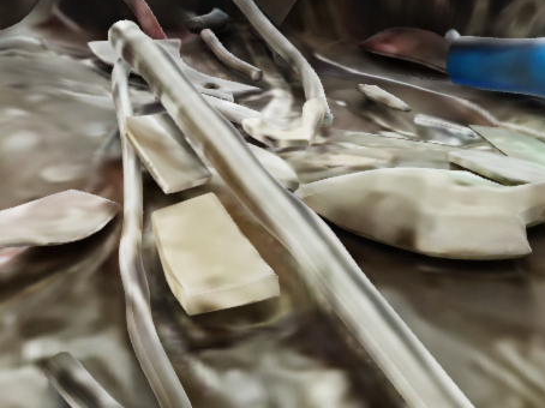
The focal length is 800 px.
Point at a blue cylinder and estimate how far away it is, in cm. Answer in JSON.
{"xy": [525, 70], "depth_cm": 30.6}
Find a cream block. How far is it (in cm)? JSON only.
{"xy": [199, 246], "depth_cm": 17.5}
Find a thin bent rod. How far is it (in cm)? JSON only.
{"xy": [148, 353], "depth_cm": 14.8}
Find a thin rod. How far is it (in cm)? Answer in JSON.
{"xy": [305, 234], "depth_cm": 16.6}
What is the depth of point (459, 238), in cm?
17.4
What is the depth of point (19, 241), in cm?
16.1
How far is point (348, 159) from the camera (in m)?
0.241
